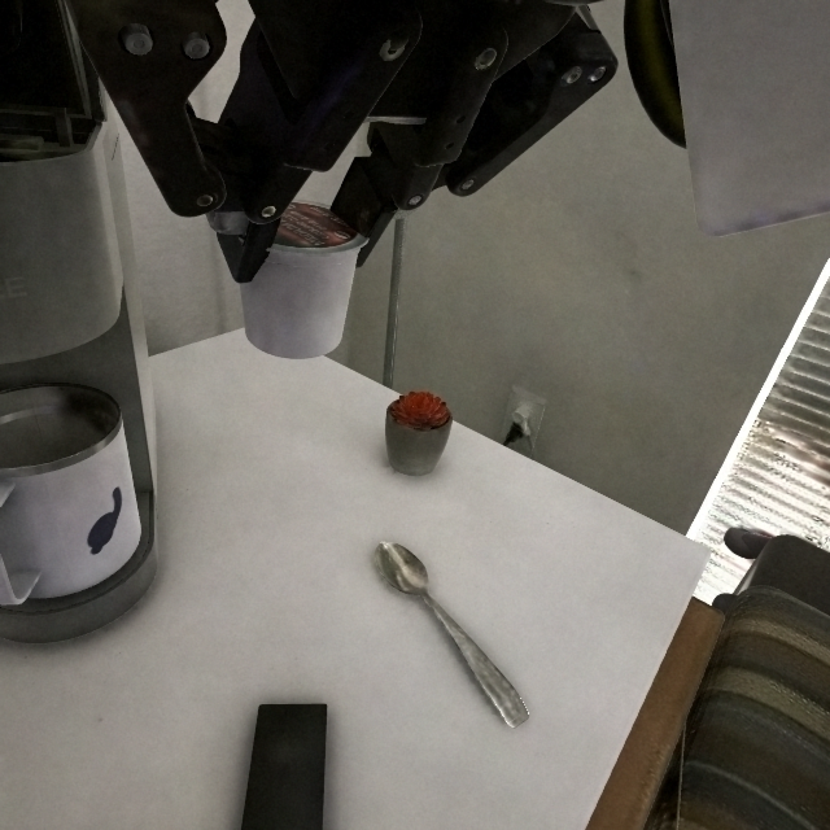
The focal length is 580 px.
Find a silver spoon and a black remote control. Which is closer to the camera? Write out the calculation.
Silver spoon: at (402, 567), depth: about 43.8 cm
Black remote control: at (275, 780), depth: about 29.2 cm
Compare the depths: 29.2 < 43.8
Answer: black remote control
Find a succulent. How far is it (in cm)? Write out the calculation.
Position in the image: (405, 429)
Opposite edges: (418, 393), (418, 475)
Span in pixels = 475 - 393 = 82 px
Physical span: about 7.7 cm
Depth = focal length * physical span / span in pixels = 580 * 7.7 / 82 = 54.5 cm
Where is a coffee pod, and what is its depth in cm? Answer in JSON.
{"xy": [295, 282], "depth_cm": 18.9}
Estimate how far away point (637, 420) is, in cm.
91.8
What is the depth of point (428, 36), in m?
0.125
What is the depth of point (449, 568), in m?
0.445
